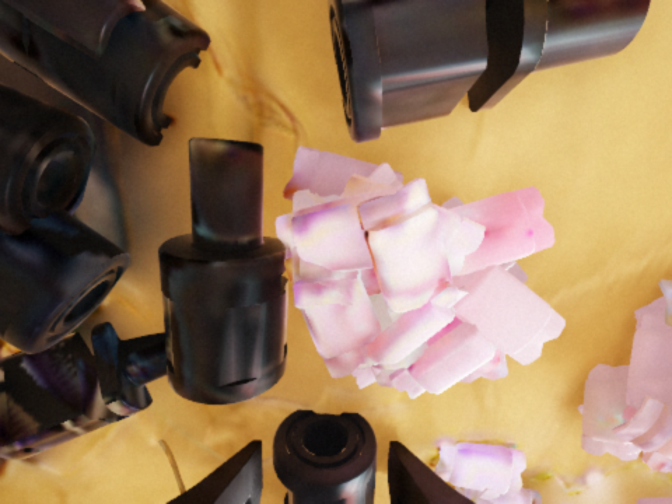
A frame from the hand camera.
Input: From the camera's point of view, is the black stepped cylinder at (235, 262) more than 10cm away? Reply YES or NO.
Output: NO.
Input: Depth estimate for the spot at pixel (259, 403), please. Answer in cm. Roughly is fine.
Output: 10cm, roughly.
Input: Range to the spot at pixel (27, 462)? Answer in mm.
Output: Around 94mm.
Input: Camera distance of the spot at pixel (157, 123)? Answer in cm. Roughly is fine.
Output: 7cm, roughly.
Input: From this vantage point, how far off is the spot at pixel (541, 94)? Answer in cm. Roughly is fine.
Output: I'd estimate 7cm.
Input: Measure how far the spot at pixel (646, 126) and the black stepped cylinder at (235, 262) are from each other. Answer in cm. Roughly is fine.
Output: Estimated: 10cm.
